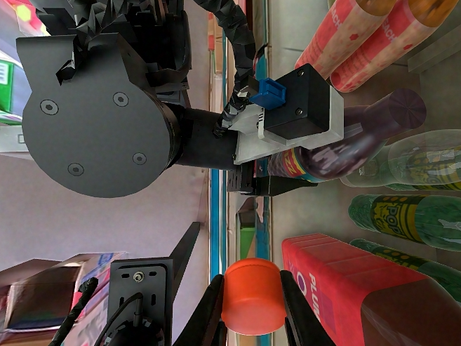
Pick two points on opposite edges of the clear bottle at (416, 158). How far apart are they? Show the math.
Actual span ≈ 6.1 cm
Edge pixels: (414, 135), (419, 185)
Apparent span = sqrt((419 - 414)^2 + (185 - 135)^2) = 50 px
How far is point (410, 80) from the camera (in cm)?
40.9
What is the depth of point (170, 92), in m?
0.290
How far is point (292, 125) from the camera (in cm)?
10.0
